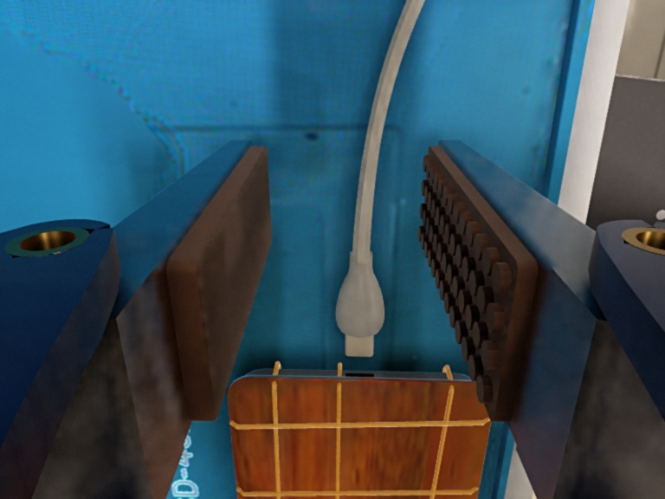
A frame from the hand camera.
From where this photo was taken, how far away is the white charging lead plug @ x=357, y=312?
Answer: around 0.137 m
Which one is closer up, the wood textured phone @ x=402, y=399 or the spot at x=358, y=8?
Answer: the spot at x=358, y=8
Is it the white charging cable @ x=370, y=176 or the spot at x=453, y=376 that's farther from the camera?
Answer: the spot at x=453, y=376
Is the spot at x=391, y=478 at a shallower depth than the spot at x=29, y=61?
Answer: no
Work out how far the spot at x=419, y=295 is from the camera's viewpoint.
Answer: around 0.145 m
Say how far the white charging lead plug @ x=357, y=312 is from the wood textured phone @ x=402, y=399.
Answer: around 0.029 m
Need depth of the spot at x=412, y=175 from the camera.
Answer: around 0.131 m
Tell me how far into the scene the spot at x=113, y=155 sits, measured from the camera.
Answer: around 0.130 m
